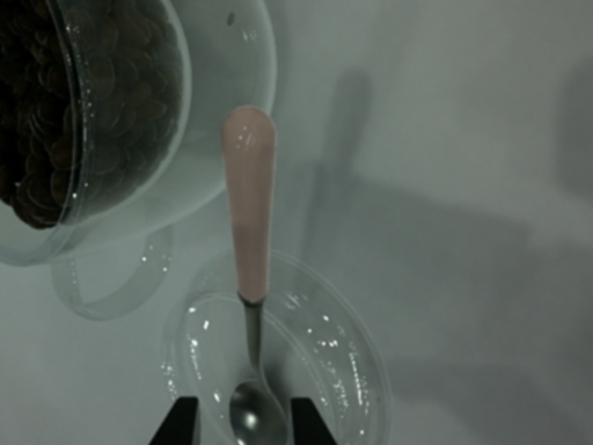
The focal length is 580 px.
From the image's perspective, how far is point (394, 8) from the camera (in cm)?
15.1

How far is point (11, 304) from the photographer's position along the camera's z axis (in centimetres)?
33.7

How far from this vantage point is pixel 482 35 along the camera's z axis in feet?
0.462

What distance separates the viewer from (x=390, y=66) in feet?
0.513

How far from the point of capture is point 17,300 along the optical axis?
0.330 m

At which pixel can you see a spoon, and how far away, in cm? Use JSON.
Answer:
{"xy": [256, 410], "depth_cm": 22.3}

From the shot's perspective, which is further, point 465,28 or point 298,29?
point 298,29

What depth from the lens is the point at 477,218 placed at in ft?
0.508

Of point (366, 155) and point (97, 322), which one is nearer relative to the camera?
point (366, 155)

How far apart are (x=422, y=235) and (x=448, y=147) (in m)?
0.027

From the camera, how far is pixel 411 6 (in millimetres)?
149

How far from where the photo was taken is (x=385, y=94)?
6.29 inches

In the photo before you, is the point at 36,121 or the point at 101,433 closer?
the point at 36,121

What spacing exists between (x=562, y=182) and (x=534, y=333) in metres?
0.041

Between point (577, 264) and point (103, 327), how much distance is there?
0.708 feet

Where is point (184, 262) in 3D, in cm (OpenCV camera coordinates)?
(-4.5, 1.6, 23.0)

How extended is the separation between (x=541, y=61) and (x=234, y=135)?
73 millimetres

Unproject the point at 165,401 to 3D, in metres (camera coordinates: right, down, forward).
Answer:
(-0.061, 0.082, 0.266)
